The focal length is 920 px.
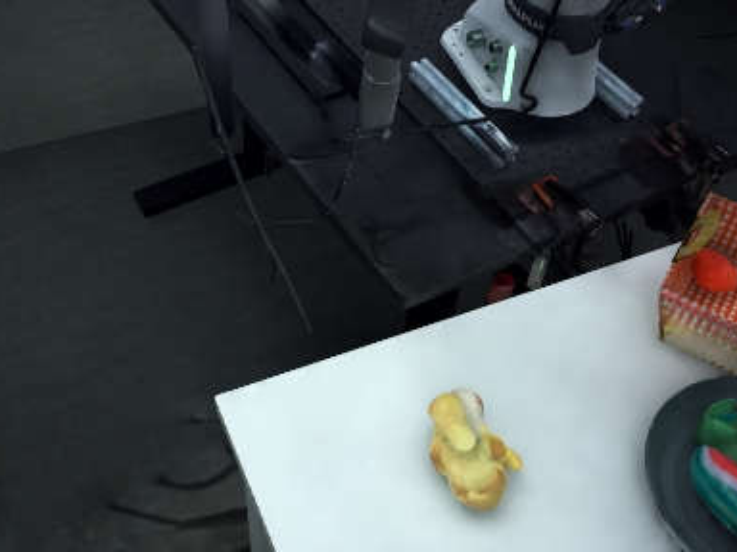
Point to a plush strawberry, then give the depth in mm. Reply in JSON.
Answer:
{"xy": [705, 269], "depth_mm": 1082}

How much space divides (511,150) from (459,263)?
6.64 inches

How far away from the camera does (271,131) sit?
122.7cm

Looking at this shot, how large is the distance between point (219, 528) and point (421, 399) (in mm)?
841

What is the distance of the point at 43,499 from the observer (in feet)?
5.636

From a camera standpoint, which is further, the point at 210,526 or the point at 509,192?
the point at 210,526

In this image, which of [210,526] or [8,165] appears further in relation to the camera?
[8,165]

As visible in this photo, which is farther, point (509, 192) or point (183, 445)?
point (183, 445)

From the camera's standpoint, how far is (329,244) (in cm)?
216.5

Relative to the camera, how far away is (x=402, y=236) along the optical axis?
44.15 inches

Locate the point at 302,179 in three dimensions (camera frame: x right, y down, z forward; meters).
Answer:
(-0.085, -0.124, 1.179)

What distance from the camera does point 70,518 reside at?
5.569 feet

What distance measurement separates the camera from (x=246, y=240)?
215.8 cm

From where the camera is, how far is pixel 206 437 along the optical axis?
5.977 ft

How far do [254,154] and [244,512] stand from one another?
0.890 metres

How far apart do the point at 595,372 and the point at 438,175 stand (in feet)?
1.065

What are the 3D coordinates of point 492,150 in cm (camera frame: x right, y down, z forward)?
(15.5, -15.8, 116.7)

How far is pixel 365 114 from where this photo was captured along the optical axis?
825 millimetres
